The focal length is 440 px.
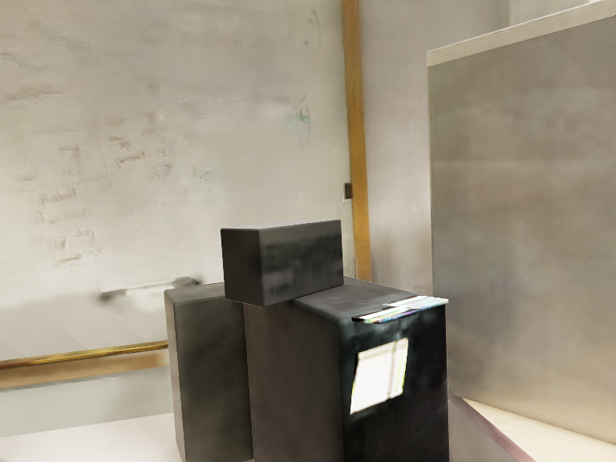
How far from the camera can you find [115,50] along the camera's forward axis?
115.5 cm

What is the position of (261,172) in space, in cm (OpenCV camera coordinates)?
(-13.4, -16.6, 126.0)

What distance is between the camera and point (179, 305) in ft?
2.912

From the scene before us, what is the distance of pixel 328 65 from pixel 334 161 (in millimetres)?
277

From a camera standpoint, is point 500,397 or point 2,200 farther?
point 2,200

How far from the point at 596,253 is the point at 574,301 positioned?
85 mm

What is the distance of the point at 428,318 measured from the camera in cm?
66.1

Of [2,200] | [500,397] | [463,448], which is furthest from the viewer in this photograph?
[2,200]

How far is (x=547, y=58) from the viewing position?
70.7 centimetres

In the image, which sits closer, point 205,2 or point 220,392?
point 220,392

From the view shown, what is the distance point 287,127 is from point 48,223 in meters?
0.687

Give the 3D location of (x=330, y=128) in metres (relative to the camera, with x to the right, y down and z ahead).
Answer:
(0.065, -0.300, 1.294)

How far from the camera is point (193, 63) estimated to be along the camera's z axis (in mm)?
1199

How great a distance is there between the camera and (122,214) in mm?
1187

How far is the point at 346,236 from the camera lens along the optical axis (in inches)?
52.33

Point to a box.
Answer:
(273, 270)

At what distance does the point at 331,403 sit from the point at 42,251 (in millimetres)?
911

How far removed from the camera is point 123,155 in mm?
1177
